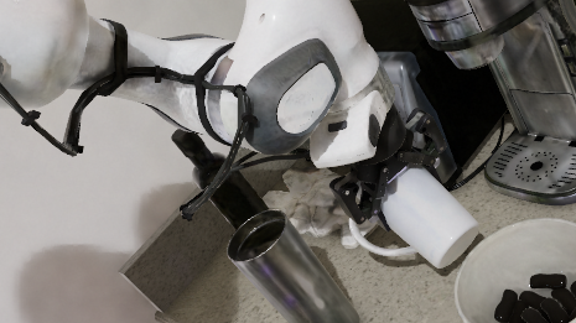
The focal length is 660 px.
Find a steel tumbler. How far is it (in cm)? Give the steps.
Pixel: (325, 313)
Edge pixels: (272, 305), (320, 261)
Size in pixels = √((320 - 272)² + (305 - 261)²) = 65 px
Actual size ≈ 7.4 cm
Distance = focal length × actual size / size in pixels = 660 × 7.4 / 65 = 75.1 cm
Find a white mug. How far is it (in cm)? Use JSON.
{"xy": [413, 214], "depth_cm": 75.9}
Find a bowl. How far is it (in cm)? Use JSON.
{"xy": [566, 239], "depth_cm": 70.0}
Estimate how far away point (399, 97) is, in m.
0.864
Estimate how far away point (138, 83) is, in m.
0.593
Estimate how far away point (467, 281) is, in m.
0.711
